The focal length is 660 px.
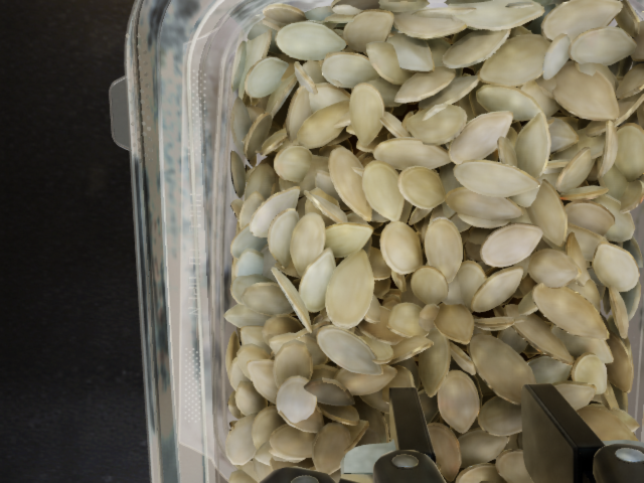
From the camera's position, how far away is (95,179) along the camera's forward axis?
0.730 feet

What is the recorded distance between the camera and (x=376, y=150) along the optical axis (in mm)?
169

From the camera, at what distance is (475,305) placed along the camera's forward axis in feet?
0.58

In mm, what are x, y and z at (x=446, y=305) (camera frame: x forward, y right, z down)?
(184, 35, 18)

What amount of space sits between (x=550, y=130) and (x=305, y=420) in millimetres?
98

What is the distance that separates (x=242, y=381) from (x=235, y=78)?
0.08 metres

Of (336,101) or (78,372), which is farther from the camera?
(78,372)

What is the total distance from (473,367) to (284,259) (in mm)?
57

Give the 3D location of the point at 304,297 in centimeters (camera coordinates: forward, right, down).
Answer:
(17.4, -0.5, 1.5)

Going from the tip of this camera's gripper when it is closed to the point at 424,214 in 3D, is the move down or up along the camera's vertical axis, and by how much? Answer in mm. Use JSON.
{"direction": "up", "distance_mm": 51}

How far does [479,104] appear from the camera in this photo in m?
0.17

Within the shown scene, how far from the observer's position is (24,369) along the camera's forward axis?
0.23 m

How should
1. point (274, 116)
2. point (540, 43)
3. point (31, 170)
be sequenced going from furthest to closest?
point (31, 170) → point (274, 116) → point (540, 43)

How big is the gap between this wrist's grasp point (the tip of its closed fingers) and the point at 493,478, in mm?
25

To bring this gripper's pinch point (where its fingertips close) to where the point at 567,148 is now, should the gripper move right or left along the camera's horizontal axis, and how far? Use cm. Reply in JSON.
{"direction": "right", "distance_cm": 2.7}

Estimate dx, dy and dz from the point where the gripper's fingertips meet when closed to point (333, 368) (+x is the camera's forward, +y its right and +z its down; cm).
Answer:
(1.2, -3.4, -1.0)

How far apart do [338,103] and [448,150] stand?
0.03 m

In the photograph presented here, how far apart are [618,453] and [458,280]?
71 millimetres

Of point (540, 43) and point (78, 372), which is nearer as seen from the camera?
point (540, 43)

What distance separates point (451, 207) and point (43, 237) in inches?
5.49

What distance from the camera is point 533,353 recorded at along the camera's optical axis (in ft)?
0.61

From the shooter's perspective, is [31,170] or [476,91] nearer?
[476,91]

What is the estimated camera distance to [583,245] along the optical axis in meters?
0.17

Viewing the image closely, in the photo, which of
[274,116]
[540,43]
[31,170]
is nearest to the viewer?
[540,43]

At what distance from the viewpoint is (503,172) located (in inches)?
6.41

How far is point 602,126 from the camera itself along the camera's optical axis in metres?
0.17

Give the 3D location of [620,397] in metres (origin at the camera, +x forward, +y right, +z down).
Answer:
(0.182, 0.082, 0.043)
